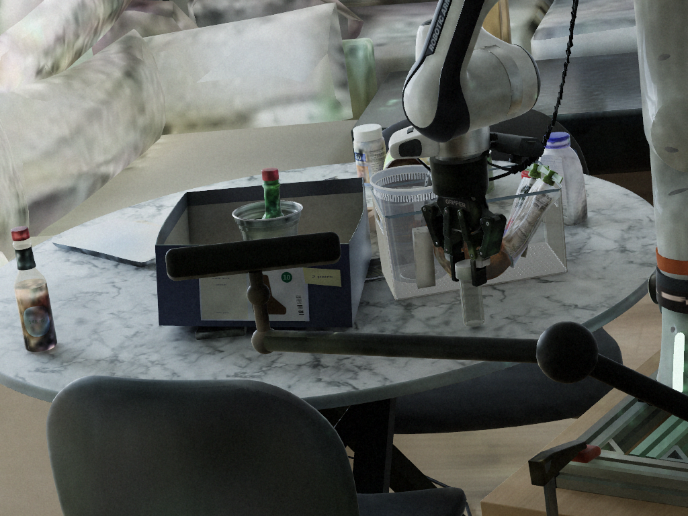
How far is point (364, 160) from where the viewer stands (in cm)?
348.1

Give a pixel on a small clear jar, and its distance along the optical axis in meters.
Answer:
(470,306), 2.807 meters

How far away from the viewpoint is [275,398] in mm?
2575

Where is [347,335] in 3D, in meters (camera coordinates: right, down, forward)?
(0.004, 0.075, 2.063)

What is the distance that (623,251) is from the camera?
3.038 m

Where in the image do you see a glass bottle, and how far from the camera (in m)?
(35,308), 2.919 m

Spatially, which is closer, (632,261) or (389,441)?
(632,261)

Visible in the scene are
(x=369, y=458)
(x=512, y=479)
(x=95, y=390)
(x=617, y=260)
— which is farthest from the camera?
(x=369, y=458)

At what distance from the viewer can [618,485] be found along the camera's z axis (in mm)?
2345

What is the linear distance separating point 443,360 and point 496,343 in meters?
0.795

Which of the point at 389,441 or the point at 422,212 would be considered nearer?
the point at 422,212

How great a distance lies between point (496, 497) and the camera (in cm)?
239.0

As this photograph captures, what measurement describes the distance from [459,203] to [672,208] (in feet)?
1.329

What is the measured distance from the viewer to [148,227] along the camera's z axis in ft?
11.164

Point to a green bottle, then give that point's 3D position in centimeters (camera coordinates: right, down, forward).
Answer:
(275, 195), at (-9.7, -8.7, 299.1)

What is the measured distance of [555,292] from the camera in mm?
2912

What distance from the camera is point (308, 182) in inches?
123.60

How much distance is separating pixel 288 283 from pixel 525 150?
14.67 inches

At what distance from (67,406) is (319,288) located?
38.9 cm

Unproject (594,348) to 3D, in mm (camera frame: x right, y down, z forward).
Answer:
(221, 80, 1876)
